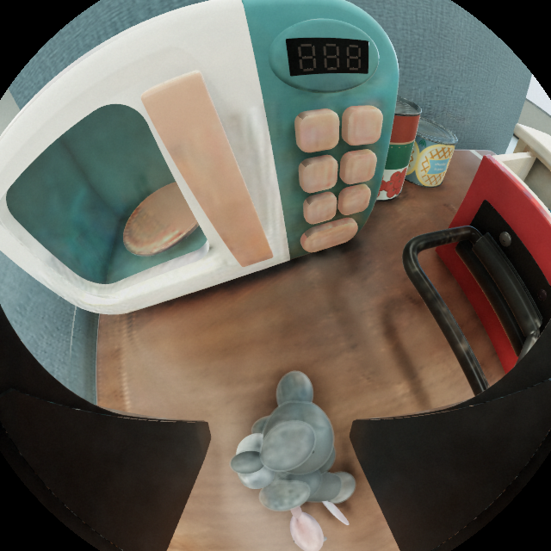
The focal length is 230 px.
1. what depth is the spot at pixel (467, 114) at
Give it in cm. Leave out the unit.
17.0
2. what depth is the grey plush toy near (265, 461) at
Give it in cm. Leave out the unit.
6.4
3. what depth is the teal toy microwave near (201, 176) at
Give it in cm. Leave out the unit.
6.6
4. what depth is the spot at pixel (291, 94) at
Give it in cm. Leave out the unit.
6.2
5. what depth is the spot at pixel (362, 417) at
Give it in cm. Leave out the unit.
9.9
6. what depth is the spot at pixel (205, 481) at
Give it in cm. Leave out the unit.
8.8
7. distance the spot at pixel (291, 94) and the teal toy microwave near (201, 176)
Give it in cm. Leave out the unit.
4.4
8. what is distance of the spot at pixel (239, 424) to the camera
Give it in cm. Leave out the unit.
10.7
